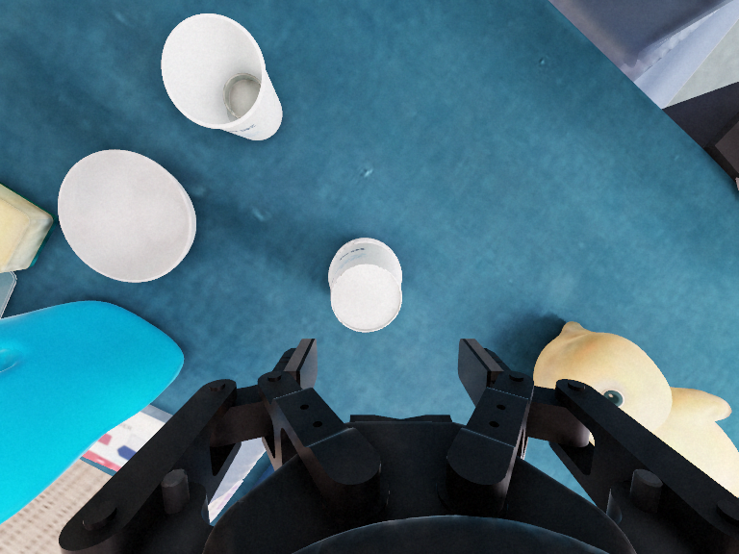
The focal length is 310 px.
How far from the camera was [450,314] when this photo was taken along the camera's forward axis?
35.1 centimetres

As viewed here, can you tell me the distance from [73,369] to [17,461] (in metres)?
0.076

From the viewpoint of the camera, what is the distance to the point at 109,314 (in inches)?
12.40

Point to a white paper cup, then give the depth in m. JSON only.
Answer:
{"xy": [198, 84], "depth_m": 0.256}

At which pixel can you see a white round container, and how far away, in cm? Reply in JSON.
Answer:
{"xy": [117, 222], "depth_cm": 30.8}

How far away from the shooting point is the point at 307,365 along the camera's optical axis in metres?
0.135

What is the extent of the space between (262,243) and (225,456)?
0.258m

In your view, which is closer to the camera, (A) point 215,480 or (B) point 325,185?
(A) point 215,480

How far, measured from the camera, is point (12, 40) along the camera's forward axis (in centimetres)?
28.9

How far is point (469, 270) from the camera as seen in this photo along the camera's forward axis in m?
0.342

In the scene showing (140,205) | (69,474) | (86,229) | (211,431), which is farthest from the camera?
(69,474)

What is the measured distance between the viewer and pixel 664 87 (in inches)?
24.34

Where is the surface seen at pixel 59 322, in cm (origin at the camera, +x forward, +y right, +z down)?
(27.5, -27.9, 4.1)

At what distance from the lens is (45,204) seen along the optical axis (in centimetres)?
31.9

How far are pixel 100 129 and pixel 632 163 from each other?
0.547 m

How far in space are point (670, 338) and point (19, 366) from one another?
630 mm

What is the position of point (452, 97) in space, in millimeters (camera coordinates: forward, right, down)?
(307, 83, -180)

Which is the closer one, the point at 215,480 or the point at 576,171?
the point at 215,480

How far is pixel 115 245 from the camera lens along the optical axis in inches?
11.96
